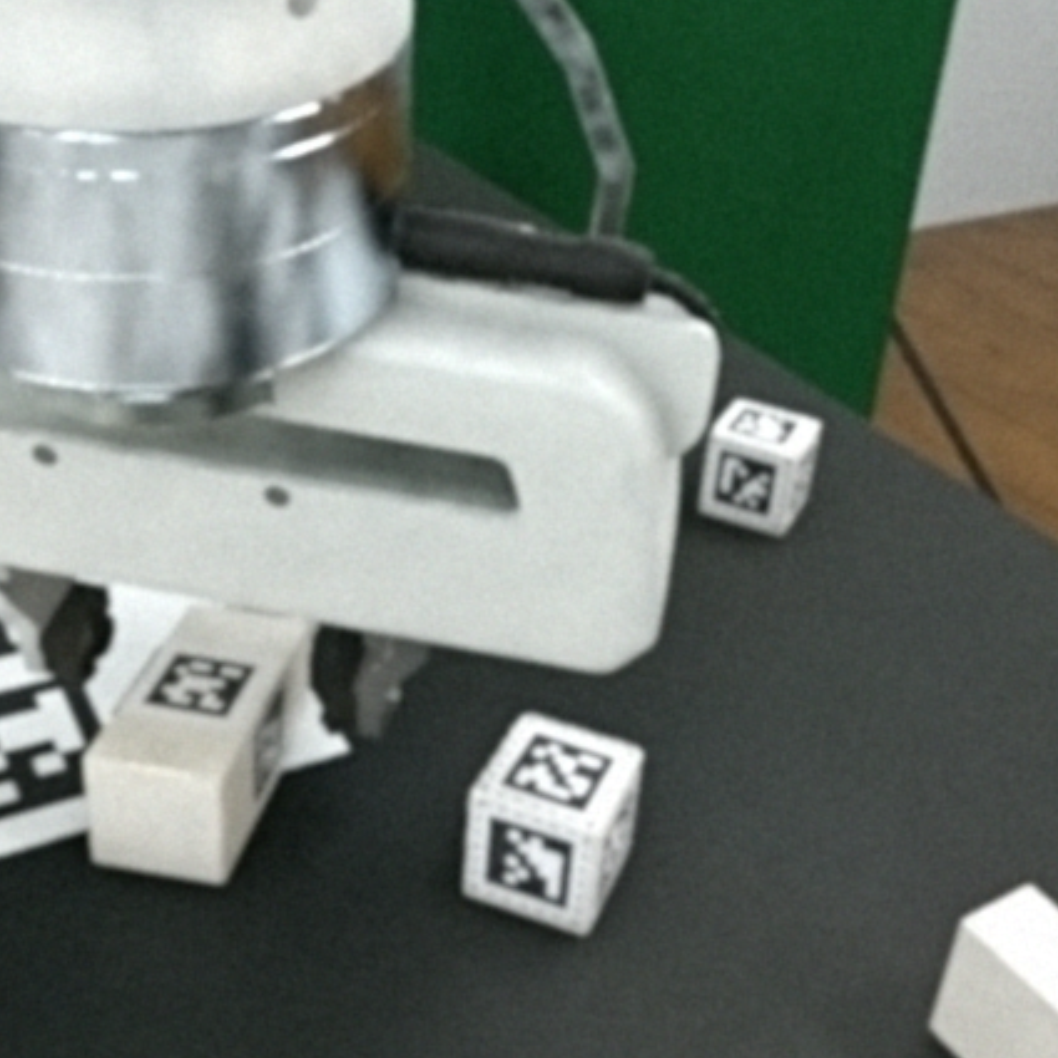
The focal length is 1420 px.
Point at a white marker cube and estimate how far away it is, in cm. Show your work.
Position in the image: (526, 865)
Endpoints: (519, 911), (579, 729)
Size in the image = √((579 - 519)² + (911 - 729)²) = 192 px
Real size ≈ 4.1 cm
Depth = focal length · real size / size in the image = 1420 · 4.1 / 192 = 30.3 cm
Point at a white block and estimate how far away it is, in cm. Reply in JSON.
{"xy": [158, 800], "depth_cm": 30.2}
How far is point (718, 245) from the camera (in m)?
1.590
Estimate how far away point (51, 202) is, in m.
0.204
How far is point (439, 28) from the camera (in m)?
1.270
